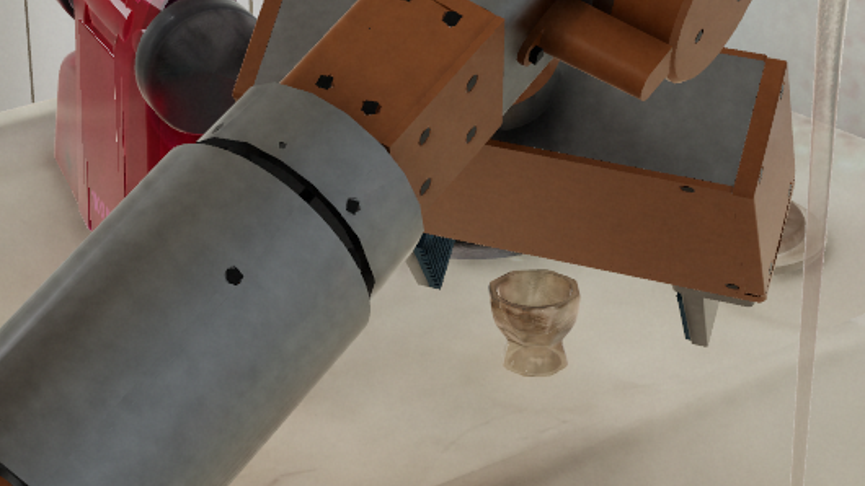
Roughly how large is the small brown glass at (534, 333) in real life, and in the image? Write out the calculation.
Physical span ~ 4.2 cm
Edges: (534, 269), (534, 376)
Apparent span = 376 - 269 = 107 px
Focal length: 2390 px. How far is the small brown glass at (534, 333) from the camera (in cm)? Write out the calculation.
Distance = focal length * physical span / apparent span = 2390 * 4.2 / 107 = 93.8 cm
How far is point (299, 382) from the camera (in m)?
0.49
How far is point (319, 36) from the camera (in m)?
0.72
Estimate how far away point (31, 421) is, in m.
0.46
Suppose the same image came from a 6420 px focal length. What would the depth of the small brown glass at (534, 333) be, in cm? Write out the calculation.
Distance = focal length * physical span / apparent span = 6420 * 4.2 / 107 = 252.0 cm
